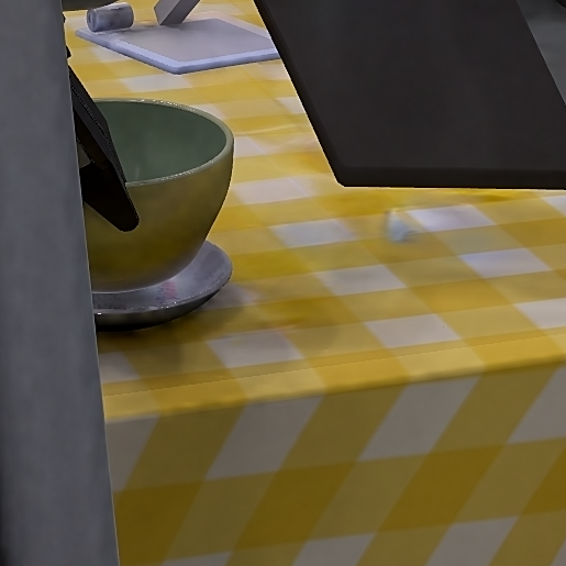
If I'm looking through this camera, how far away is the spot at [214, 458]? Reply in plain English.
Somewhere near 95.8 centimetres.
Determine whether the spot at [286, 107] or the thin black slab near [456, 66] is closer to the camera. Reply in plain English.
the thin black slab near [456, 66]
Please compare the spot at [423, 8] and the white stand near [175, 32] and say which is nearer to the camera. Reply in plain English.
The spot at [423, 8] is nearer the lens.
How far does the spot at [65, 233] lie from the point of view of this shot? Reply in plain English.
It's roughly 53.2 centimetres from the lens.
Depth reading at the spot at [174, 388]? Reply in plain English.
Approximately 96.2 centimetres.
